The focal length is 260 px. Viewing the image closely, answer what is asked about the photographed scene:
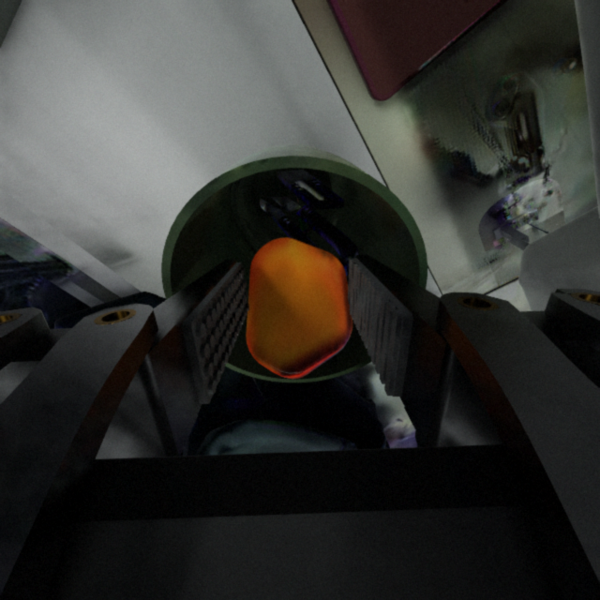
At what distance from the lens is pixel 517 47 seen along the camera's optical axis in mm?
177

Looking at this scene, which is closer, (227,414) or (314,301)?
(314,301)

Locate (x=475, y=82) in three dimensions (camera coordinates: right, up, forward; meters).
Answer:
(0.128, 0.159, 0.187)

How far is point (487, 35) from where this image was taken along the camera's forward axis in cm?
17.3

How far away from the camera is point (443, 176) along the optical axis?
0.224 metres

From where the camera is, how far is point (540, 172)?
0.224 meters

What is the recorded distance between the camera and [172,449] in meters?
0.048

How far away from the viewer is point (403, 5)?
15.7cm

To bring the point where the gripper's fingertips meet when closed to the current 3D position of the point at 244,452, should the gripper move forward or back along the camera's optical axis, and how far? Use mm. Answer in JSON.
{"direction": "forward", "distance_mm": 117}

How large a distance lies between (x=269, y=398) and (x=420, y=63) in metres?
0.305

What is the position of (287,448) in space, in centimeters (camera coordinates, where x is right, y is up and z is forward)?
(-1.1, -13.3, 22.9)

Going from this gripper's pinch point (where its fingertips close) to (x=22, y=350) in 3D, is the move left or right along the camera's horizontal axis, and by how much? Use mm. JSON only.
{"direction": "left", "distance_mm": 43}

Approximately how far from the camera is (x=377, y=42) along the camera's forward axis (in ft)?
0.546

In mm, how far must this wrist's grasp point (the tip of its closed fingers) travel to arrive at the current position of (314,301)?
10

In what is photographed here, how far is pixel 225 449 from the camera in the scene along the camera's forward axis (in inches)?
8.63

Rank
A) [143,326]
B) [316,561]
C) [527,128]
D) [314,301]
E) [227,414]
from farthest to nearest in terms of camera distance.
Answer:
[227,414] → [527,128] → [314,301] → [143,326] → [316,561]

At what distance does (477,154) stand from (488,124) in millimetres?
21

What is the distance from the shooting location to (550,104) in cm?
19.6

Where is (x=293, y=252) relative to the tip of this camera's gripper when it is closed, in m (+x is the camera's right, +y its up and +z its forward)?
(-0.002, 0.016, 0.013)

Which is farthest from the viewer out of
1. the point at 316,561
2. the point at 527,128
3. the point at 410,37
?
the point at 527,128

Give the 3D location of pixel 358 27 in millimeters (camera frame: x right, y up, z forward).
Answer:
(37, 172, 162)

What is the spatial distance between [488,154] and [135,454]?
29.4 centimetres

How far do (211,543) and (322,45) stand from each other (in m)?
0.247

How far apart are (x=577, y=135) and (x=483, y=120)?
0.271 ft

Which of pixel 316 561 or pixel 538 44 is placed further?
pixel 538 44

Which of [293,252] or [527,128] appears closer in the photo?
[293,252]
